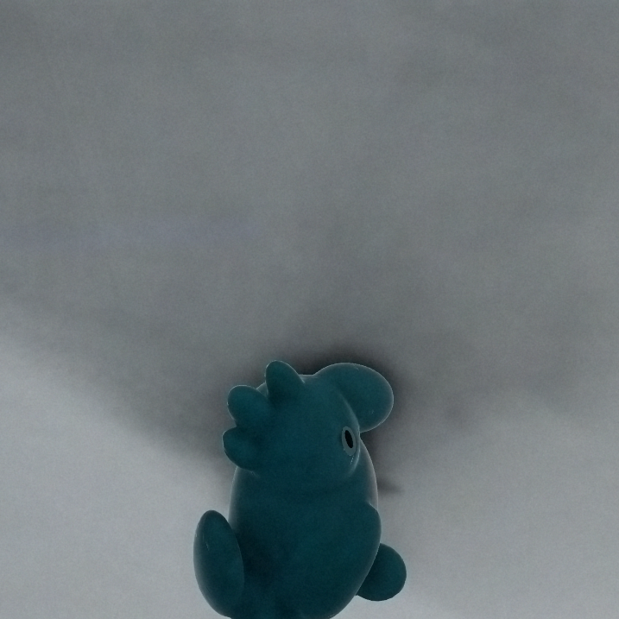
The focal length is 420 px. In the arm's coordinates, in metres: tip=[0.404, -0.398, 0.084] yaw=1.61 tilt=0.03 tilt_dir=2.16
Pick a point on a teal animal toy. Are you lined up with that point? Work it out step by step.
Teal animal toy: at (331, 533)
Spot straight below the gripper: (298, 542)
Error right in the picture ≈ 0.009 m
Error up in the picture ≈ 0.002 m
Picture right, in the arm's axes = (cos(yaw), sin(yaw)) = (cos(1.61), sin(1.61)) = (-0.039, 0.999)
Picture up, in the arm's axes = (-sin(yaw), cos(yaw)) = (-0.999, -0.039)
Move = error right × picture right + error up × picture up = 0.009 × (-0.039, 0.999) + 0.002 × (-0.999, -0.039) = (-0.002, 0.009) m
New position = tip + move = (0.404, -0.398) + (-0.002, 0.009) = (0.402, -0.389) m
Length of the move = √((-0.002)² + 0.009²) = 0.009 m
Lined up (within 0.02 m)? 0.009 < 0.02, so yes
